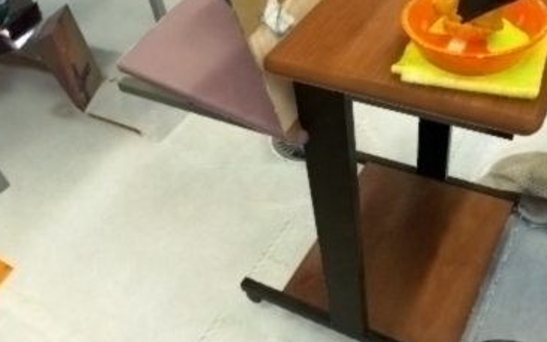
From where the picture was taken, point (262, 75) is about 74.6 centimeters away.
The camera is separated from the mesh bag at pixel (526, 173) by 146.8 centimeters.
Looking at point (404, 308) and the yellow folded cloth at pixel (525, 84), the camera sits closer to the yellow folded cloth at pixel (525, 84).
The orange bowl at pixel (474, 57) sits 57.2 centimeters from the camera.
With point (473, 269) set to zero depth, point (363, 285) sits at -18.8 centimeters.
